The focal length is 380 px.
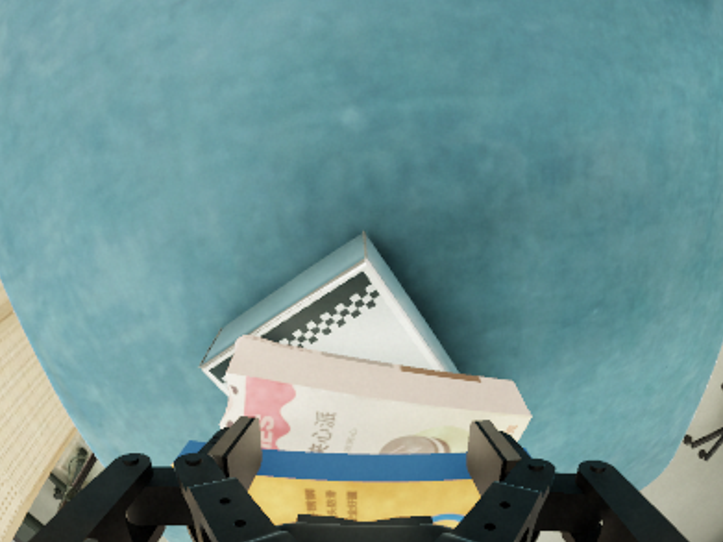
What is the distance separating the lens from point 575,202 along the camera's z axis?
0.225 meters

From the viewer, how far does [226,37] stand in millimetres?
187

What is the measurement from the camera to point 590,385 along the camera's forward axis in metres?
0.283

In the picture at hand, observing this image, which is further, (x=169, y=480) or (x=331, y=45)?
(x=331, y=45)

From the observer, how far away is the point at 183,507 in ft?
0.275

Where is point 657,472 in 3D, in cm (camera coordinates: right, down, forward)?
(40.0, 26.2, 35.0)

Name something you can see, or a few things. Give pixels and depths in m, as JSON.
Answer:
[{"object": "white box", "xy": [359, 309], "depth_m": 0.196}]

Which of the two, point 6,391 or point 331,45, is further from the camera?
point 6,391

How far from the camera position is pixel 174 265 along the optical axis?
238 millimetres

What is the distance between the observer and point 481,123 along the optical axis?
0.208 meters

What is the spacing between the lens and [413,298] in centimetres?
25.0

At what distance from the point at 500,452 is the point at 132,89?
0.891 feet

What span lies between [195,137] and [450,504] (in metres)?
0.235

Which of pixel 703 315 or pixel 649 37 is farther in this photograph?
pixel 703 315

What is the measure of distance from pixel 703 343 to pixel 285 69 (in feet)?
1.441

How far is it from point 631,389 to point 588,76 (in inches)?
11.00

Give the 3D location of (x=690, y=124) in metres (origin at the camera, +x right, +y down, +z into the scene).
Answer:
(0.249, -0.118, 0.199)

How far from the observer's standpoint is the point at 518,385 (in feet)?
0.917
